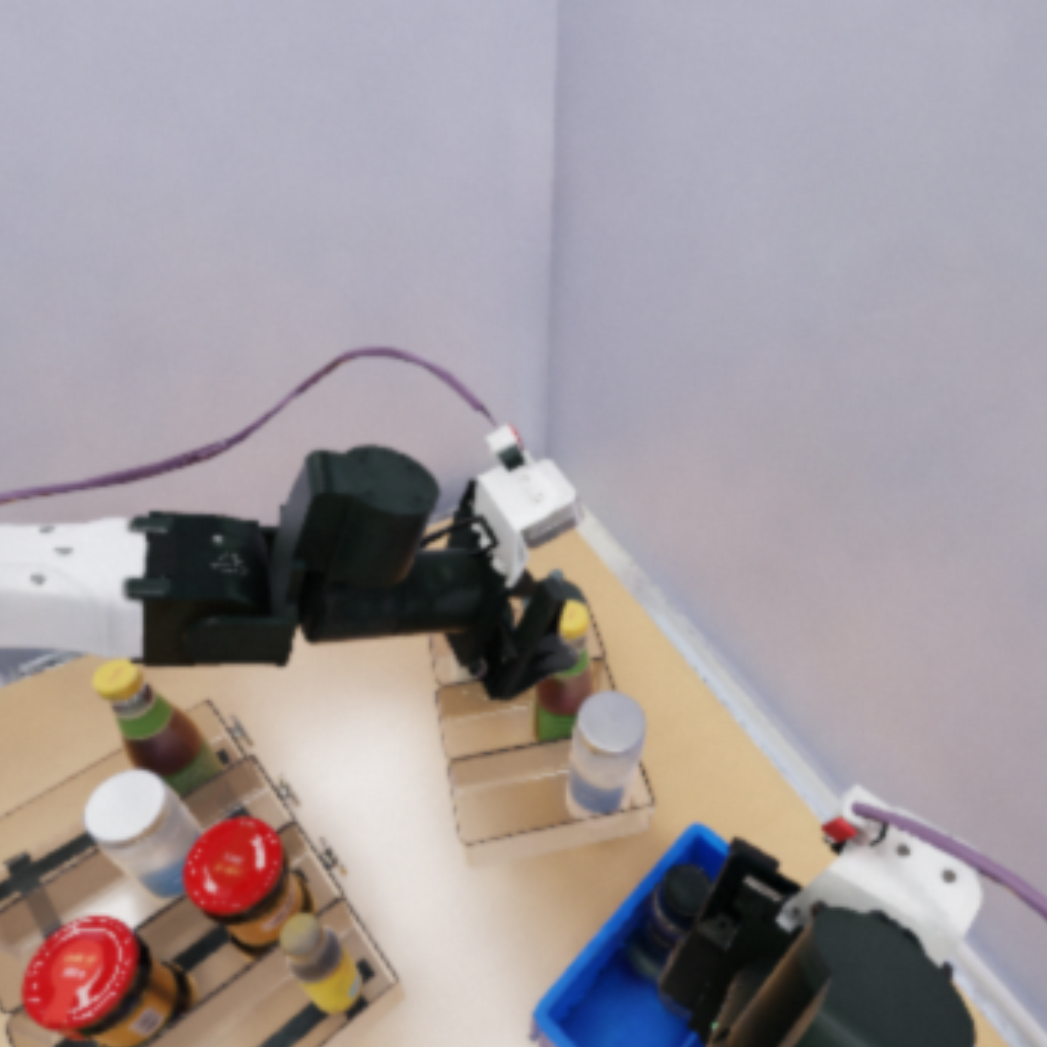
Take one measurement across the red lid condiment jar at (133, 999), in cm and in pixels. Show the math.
Real size ≈ 7.6 cm
Edges: (94, 1039), (171, 962)
Apparent size = √((171 - 94)² + (1039 - 962)²) = 109 px
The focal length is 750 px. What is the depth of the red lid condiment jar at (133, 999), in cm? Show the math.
Depth = focal length × real size / apparent size = 750 × 7.6 / 109 = 52.3 cm
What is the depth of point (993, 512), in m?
0.482
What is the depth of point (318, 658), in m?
0.810
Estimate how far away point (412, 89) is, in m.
0.667
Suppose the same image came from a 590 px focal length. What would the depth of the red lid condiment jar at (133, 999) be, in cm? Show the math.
Depth = focal length × real size / apparent size = 590 × 7.6 / 109 = 41.1 cm
